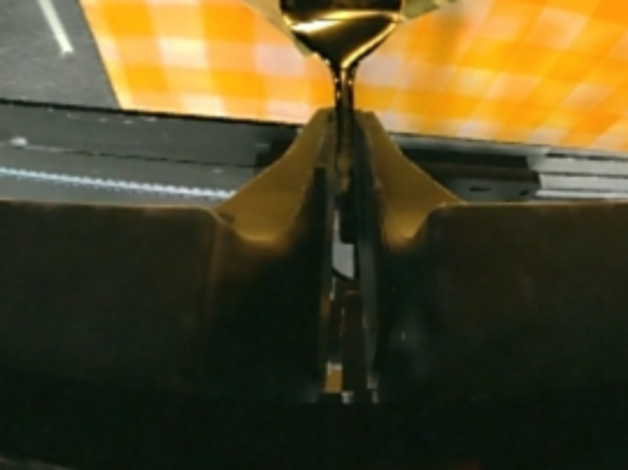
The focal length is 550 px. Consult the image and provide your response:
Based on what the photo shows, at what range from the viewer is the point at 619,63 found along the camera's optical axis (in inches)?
9.84

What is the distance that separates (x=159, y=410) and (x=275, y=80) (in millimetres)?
273

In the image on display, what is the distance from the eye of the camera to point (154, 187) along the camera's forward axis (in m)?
0.456

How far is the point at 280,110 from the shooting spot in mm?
317

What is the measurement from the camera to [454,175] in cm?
35.3

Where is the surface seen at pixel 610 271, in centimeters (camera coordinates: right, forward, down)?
(1.9, 3.3, 0.3)

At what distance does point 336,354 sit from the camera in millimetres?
324

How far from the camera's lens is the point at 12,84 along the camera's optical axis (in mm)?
314

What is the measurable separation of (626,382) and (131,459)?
0.029 m

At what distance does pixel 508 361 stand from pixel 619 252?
0.011 metres

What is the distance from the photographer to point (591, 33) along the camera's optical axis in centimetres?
22.9

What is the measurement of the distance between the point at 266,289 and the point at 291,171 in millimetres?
45

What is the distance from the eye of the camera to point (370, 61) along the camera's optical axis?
0.265 m

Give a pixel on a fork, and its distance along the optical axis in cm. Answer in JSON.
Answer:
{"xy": [336, 19], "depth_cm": 10.2}

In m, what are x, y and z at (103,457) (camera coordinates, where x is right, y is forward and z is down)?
(-0.012, 0.029, 0.013)
